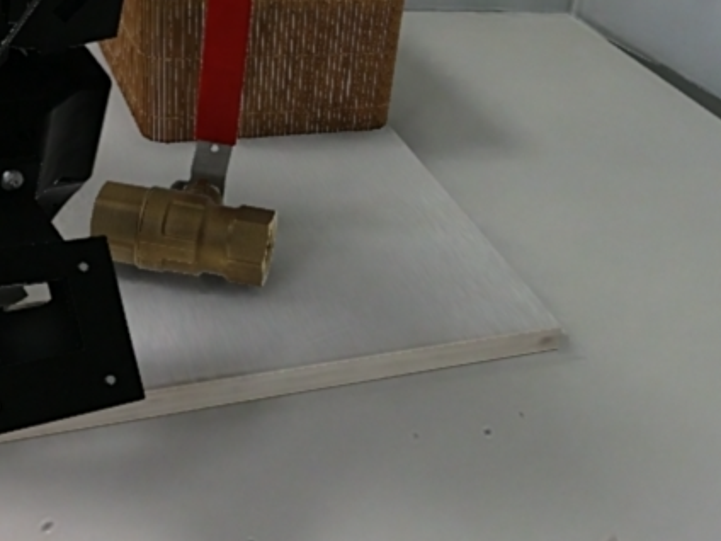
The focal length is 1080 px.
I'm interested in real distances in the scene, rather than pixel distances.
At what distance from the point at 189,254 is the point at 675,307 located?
0.192 metres

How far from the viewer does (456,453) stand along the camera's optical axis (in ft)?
1.103

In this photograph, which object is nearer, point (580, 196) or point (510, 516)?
point (510, 516)

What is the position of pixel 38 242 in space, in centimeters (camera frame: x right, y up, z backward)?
(-7.6, 0.7, -26.2)

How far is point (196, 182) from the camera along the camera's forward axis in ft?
1.361

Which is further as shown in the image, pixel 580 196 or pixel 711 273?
pixel 580 196

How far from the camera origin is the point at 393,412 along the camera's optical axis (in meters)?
0.351

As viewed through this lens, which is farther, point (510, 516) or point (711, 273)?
point (711, 273)

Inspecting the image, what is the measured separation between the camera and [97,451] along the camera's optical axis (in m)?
0.325

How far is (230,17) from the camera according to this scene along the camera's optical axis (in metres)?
0.396

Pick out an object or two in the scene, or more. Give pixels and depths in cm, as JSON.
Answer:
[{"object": "brass ball valve", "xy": [225, 245], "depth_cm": 37.4}]

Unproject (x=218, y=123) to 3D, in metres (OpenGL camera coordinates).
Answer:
(-0.053, 0.056, -0.412)

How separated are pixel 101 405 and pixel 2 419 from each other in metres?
0.023

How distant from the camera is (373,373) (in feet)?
1.193

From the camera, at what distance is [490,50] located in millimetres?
673

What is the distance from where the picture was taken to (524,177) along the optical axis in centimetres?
51.5

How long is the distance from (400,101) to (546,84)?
0.100 meters
